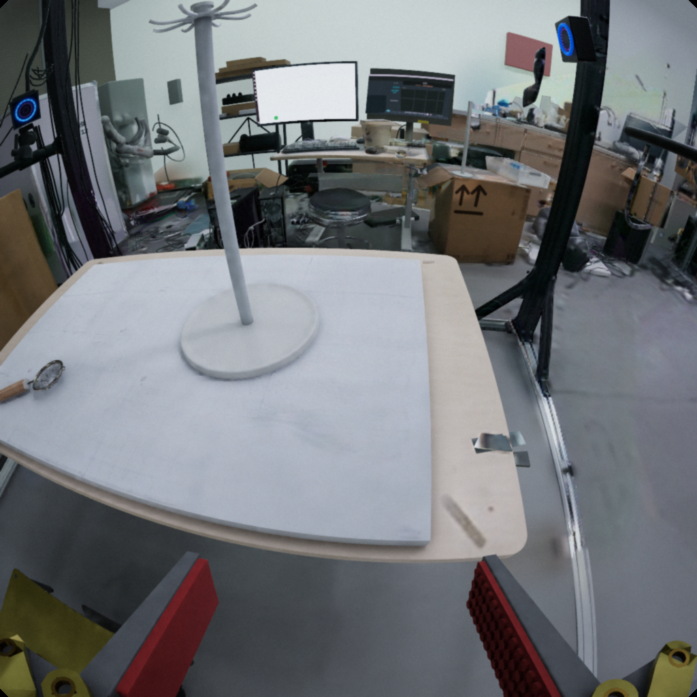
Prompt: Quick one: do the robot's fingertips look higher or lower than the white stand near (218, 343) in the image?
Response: Lower.

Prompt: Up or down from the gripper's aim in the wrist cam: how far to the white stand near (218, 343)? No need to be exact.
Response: Up 6 cm.

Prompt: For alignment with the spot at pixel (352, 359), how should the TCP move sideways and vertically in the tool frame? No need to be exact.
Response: Right 1 cm, then up 4 cm.

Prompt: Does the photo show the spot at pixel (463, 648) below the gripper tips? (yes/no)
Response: Yes.

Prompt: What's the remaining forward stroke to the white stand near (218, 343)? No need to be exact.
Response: About 35 cm.

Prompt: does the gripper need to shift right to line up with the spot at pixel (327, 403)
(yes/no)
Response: No.

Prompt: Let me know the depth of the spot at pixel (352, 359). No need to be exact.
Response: About 43 cm.

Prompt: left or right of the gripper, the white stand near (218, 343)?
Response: Left.

